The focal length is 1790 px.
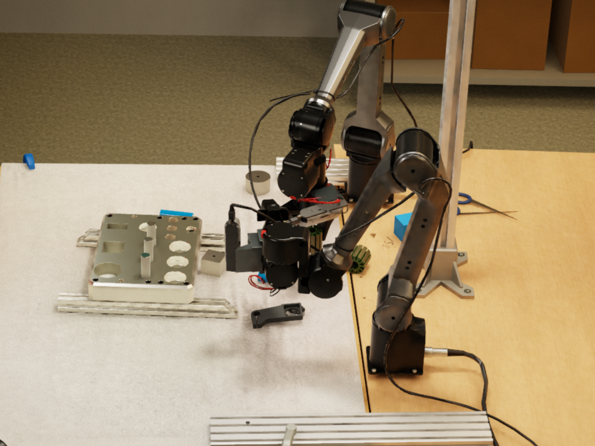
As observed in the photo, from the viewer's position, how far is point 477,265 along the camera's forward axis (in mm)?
3401

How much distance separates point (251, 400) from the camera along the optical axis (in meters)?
3.007

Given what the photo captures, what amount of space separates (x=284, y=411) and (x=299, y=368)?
12.7cm

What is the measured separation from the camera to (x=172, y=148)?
528.5cm

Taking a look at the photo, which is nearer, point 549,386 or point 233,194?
point 549,386

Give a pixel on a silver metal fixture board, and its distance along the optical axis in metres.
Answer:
[131, 256], 3.261 metres

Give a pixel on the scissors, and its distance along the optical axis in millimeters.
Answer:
(463, 202), 3590 millimeters

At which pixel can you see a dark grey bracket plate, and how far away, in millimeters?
(267, 313), 3202 millimeters

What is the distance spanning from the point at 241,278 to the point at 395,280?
0.437m

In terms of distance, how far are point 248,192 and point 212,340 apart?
0.519 metres

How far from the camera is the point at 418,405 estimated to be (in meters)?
3.015

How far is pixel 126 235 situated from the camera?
3323 mm

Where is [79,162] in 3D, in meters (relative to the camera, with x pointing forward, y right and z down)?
(5.198, -0.633, -0.176)

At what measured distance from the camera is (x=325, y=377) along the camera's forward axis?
3.069 metres

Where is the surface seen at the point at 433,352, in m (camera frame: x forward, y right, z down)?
(3.089, 0.235, 0.222)

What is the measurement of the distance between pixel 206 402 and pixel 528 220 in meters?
0.877

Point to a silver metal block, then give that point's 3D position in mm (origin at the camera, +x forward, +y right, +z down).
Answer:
[217,261], at (3316, -147, 71)

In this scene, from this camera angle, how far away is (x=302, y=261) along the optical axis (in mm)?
2989

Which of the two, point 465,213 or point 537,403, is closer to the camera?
point 537,403

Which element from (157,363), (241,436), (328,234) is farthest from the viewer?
(328,234)

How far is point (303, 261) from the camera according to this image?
2988 mm
